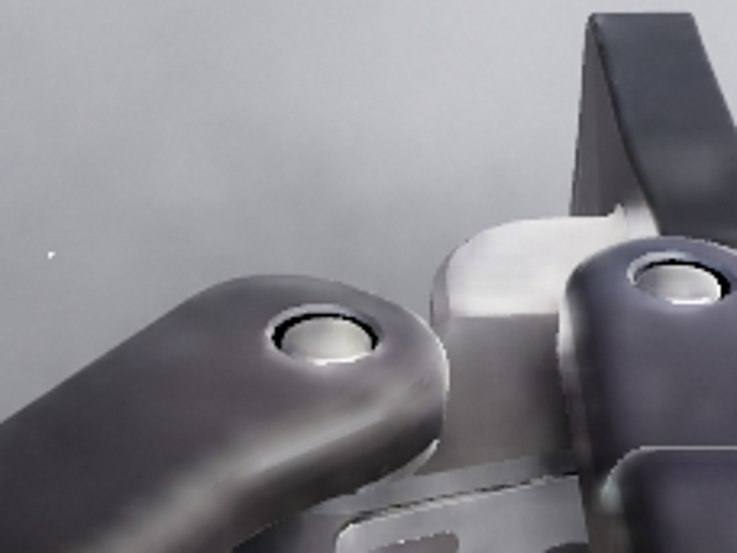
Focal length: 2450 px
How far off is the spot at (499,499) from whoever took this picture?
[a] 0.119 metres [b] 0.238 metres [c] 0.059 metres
a
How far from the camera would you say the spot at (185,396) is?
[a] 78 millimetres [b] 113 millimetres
b
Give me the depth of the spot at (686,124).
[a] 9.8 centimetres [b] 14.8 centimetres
b
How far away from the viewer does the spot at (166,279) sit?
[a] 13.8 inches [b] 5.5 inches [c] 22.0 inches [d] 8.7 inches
d
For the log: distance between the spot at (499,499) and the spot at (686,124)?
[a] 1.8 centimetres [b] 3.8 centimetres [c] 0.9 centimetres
b
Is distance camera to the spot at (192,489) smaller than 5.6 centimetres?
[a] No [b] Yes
a
